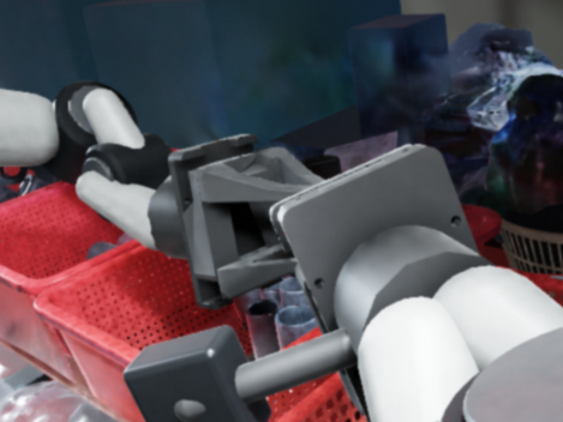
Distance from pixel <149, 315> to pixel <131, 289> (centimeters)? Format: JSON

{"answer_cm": 3}

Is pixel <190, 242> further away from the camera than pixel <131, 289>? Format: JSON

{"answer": false}

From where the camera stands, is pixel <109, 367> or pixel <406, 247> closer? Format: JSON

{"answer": "pixel <406, 247>"}

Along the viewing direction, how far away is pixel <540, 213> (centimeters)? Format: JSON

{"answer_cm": 75}

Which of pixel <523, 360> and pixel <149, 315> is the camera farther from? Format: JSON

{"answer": "pixel <149, 315>"}

